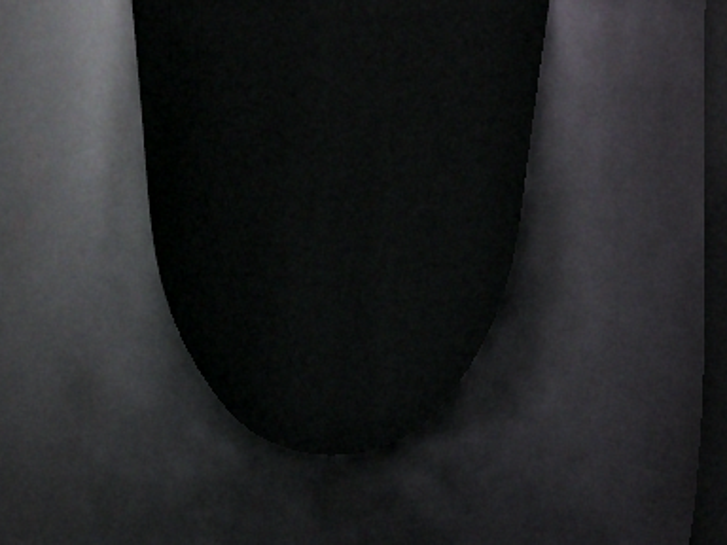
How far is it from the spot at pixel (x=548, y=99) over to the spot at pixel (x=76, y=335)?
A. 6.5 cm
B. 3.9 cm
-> A
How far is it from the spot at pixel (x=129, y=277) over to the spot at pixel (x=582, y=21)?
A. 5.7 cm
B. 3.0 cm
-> A
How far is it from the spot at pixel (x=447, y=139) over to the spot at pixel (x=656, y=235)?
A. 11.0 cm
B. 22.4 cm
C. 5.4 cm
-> C
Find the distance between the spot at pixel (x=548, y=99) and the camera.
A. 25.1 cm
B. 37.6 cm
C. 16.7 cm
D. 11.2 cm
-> D
